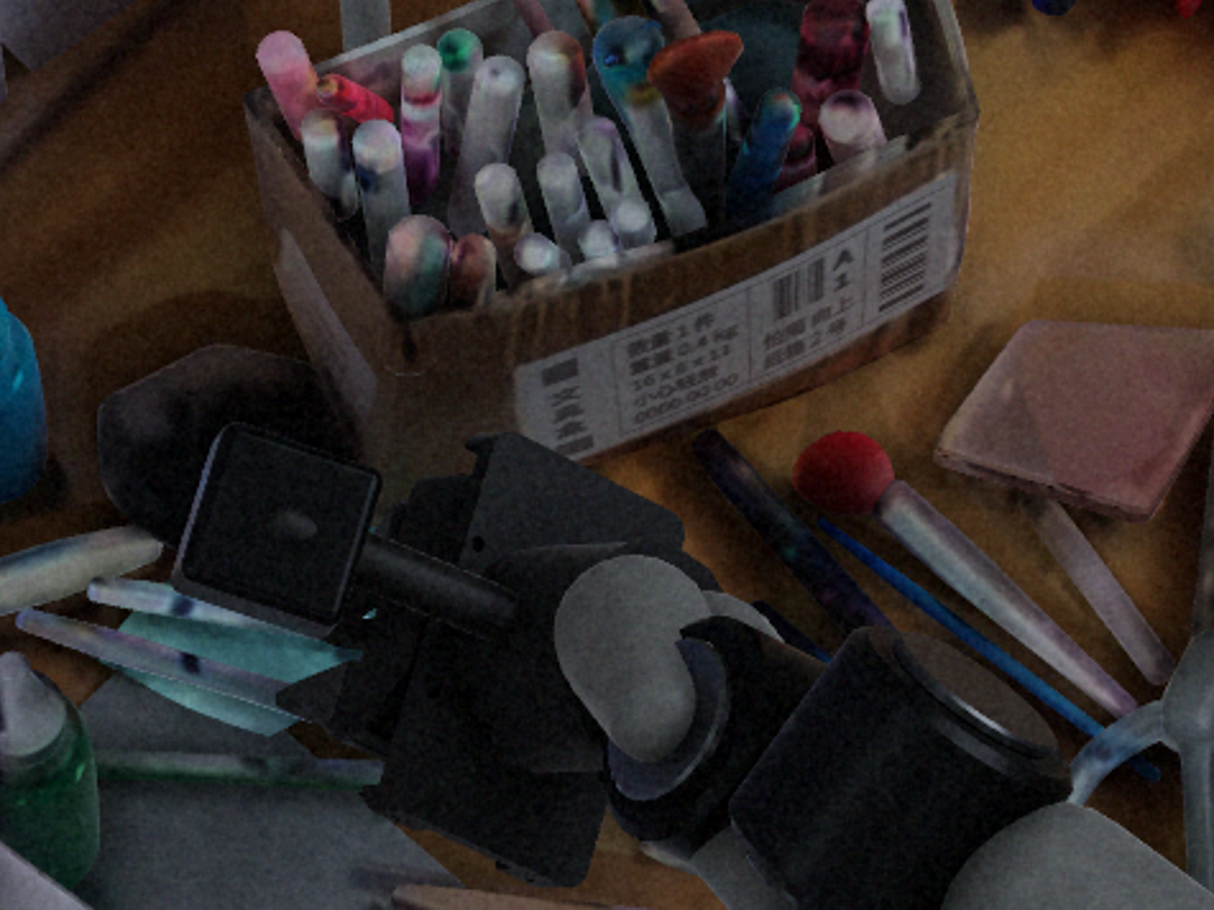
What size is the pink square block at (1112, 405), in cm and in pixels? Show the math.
Physical size ≈ 6.1 cm
Edges: (986, 368), (1201, 432)
Size in the image = √((1201 - 986)² + (432 - 368)²) = 224 px
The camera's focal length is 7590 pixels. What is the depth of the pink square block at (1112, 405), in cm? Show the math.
Distance = focal length · physical size / size in the image = 7590 · 6.1 / 224 = 206.7 cm
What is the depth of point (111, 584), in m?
2.021
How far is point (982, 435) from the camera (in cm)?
204.7
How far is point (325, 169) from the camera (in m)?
1.958
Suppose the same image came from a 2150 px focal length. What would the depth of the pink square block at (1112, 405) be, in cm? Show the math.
Distance = focal length · physical size / size in the image = 2150 · 6.1 / 224 = 58.5 cm
